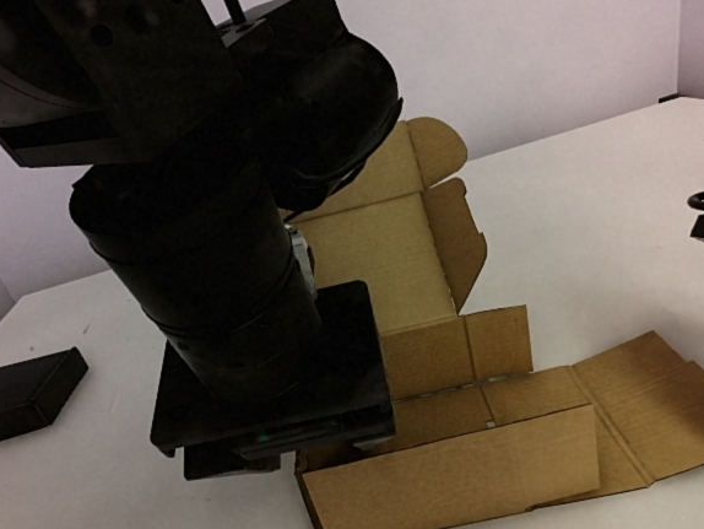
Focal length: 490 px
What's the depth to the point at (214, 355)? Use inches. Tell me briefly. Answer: About 6.8 in.
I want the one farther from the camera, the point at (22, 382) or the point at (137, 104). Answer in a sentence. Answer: It's the point at (22, 382).
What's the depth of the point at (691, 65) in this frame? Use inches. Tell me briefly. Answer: 32.4 in, roughly.
